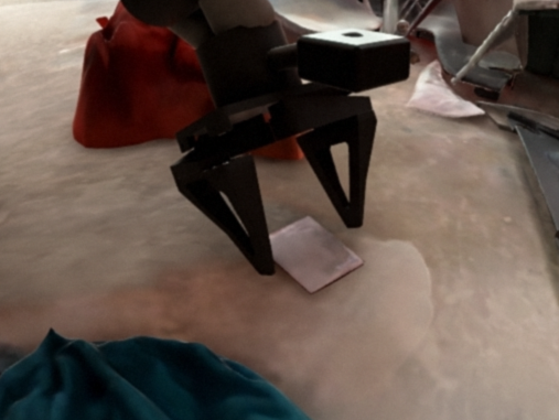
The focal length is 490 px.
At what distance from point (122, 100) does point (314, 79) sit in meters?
0.26

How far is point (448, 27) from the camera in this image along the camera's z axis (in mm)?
674

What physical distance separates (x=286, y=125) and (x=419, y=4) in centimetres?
54.9

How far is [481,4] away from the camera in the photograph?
0.61 meters

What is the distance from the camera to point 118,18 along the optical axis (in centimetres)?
43.5

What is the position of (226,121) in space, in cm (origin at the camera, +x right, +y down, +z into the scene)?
(-2.8, -4.7, 25.7)

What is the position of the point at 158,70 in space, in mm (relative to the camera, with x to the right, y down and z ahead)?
(-112, -132, 441)

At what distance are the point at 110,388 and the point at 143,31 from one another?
1.115 feet

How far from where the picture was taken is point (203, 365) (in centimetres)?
22.0

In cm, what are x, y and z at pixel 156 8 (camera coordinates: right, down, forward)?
(-7.3, -12.2, 27.3)

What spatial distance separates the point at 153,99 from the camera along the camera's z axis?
1.452ft

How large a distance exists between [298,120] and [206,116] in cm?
5.2

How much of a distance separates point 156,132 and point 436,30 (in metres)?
0.44

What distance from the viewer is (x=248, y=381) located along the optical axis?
0.21 m

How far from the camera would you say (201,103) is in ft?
1.44

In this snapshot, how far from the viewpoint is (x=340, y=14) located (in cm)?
80.7

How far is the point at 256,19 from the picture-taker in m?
0.28
